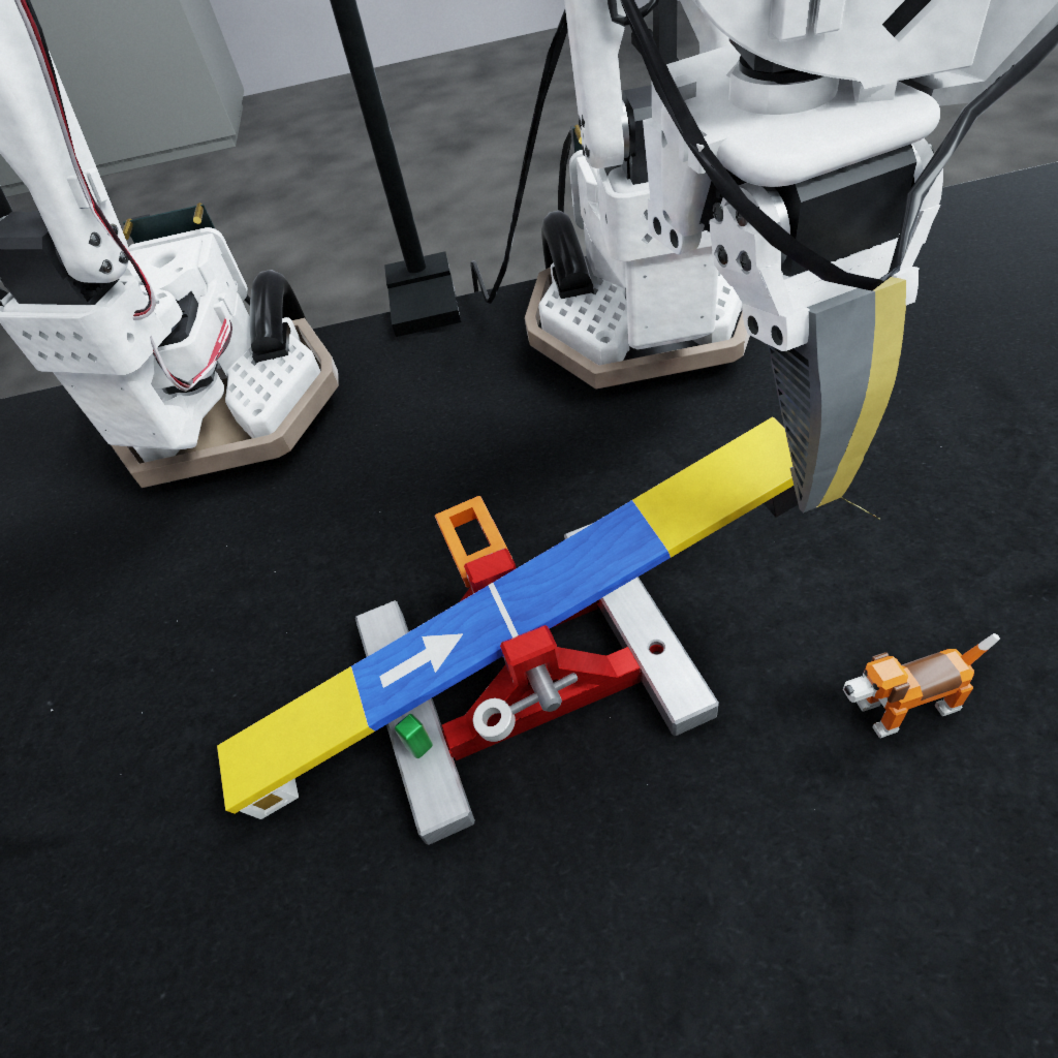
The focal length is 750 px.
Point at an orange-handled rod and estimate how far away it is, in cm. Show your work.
Pixel: (479, 512)
Opposite edges: (450, 551), (497, 530)
Size in the image = sqrt((497 - 450)**2 + (551 - 530)**2) = 51 px
Physical size ~ 2.0 cm
Depth = focal length * physical size / size in the image = 750 * 2.0 / 51 = 29.4 cm
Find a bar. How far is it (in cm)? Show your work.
Pixel: (675, 674)
Opposite edges: (640, 667), (680, 644)
Size in the image = sqrt((680 - 640)**2 + (667 - 644)**2) = 46 px
Physical size ~ 1.7 cm
Depth = focal length * physical size / size in the image = 750 * 1.7 / 46 = 27.7 cm
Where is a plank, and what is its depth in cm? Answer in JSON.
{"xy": [336, 713], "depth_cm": 26.1}
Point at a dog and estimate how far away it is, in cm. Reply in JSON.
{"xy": [954, 676], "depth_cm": 24.4}
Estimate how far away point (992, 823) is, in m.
0.235
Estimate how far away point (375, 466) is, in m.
0.379
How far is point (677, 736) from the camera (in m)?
0.268
